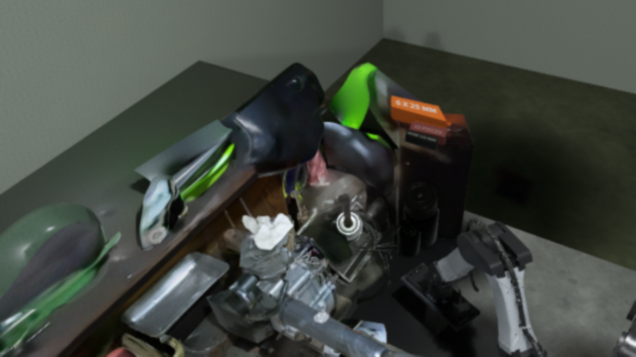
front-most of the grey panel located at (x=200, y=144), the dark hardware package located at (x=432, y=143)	grey panel
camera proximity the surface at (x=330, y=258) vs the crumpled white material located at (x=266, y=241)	crumpled white material located at (x=266, y=241)
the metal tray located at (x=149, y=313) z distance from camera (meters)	1.5
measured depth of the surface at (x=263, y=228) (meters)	1.4
